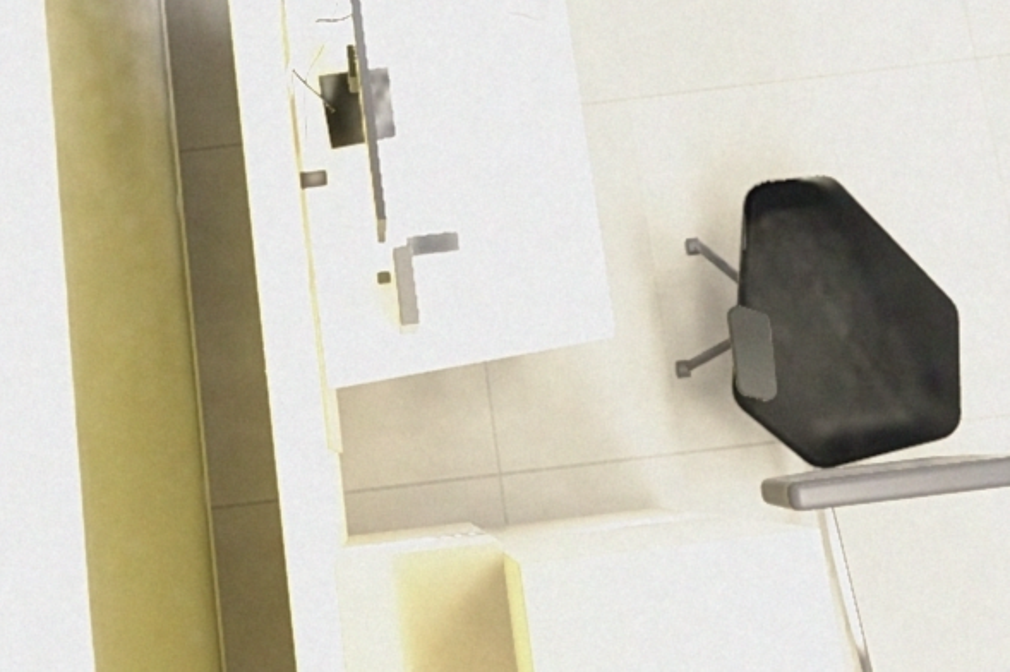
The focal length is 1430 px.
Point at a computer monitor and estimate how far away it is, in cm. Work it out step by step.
Location: (348, 88)
Edges: (325, 119), (394, 107)
Apparent size = sqrt((394 - 325)^2 + (119 - 107)^2) = 70 px
True size: about 16.3 cm
Distance = focal length * true size / apparent size = 1430 * 16.3 / 70 = 333.0 cm
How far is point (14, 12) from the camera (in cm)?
224.0
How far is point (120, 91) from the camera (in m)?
3.222
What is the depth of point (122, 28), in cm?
336.1
